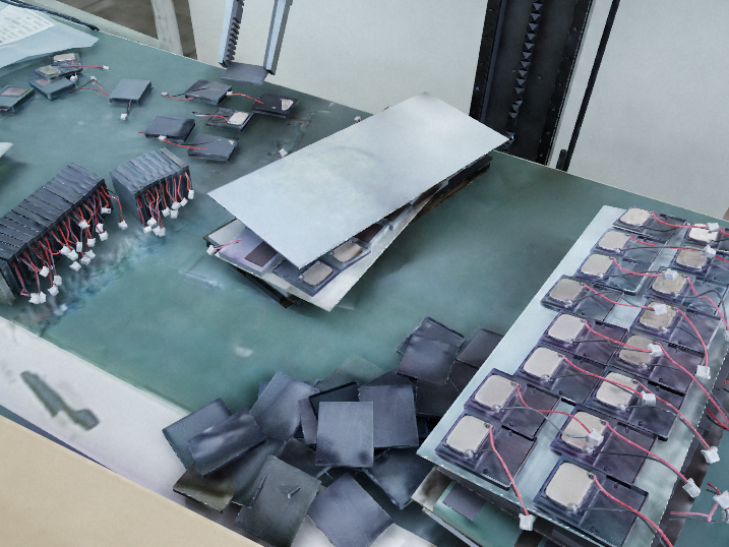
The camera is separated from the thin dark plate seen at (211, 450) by 28.2 cm.
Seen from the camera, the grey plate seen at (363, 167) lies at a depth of 40.7 cm.
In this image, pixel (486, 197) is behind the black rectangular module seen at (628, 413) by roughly 20.0 cm.
